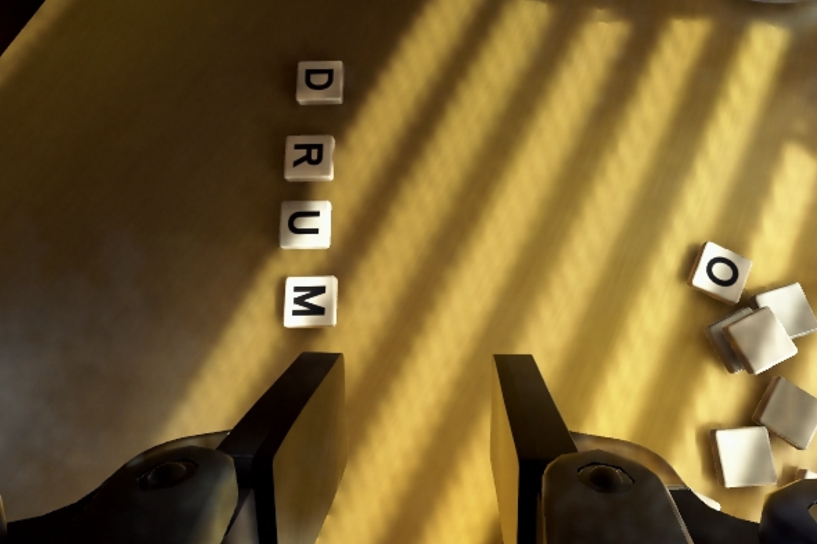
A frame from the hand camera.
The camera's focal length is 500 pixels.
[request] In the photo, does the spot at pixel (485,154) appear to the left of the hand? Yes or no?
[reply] No
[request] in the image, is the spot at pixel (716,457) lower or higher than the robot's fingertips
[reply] Lower
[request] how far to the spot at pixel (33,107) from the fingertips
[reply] Roughly 8.7 inches
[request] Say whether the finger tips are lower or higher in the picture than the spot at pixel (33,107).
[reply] Lower
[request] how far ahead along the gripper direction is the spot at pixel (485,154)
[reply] Roughly 4.7 inches
